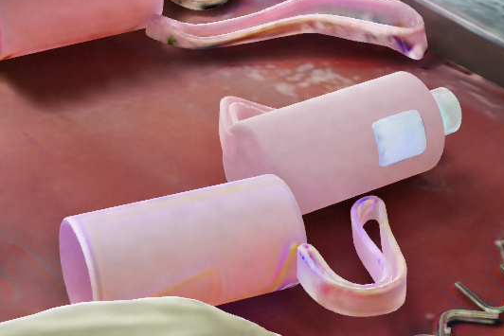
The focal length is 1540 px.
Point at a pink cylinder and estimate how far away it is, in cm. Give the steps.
Position in the image: (244, 260)
Edge pixels: (59, 234), (399, 248)
Apparent size = sqrt((399 - 59)^2 + (248 - 234)^2) = 340 px
True size: about 9.1 cm
Distance from the camera = focal length * true size / apparent size = 1540 * 9.1 / 340 = 41.2 cm
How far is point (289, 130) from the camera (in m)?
0.433
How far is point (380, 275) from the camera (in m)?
0.405
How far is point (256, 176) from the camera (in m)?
0.435
